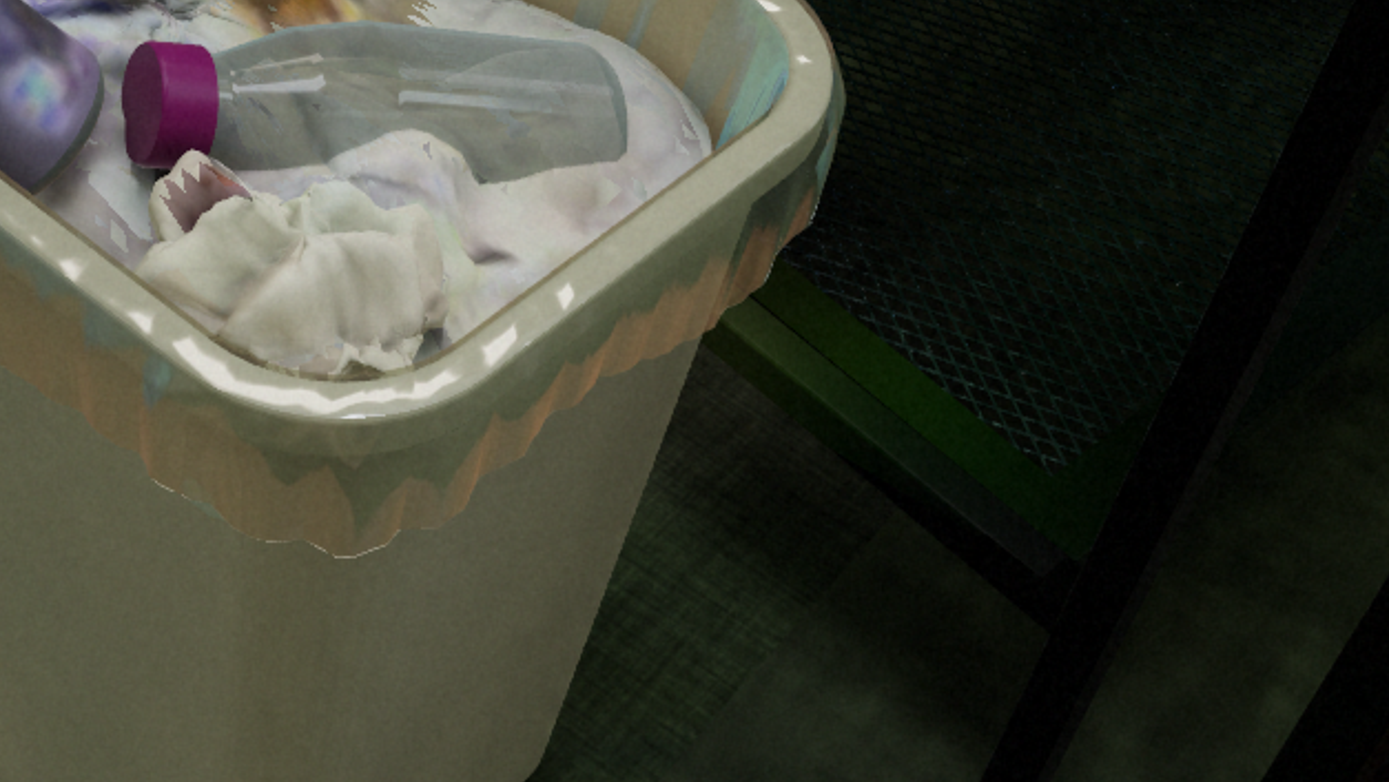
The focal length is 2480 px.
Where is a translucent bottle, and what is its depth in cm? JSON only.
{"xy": [543, 116], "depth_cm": 71.9}
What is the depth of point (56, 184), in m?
0.679
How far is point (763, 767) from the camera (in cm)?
98.0
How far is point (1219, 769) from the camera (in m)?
1.023
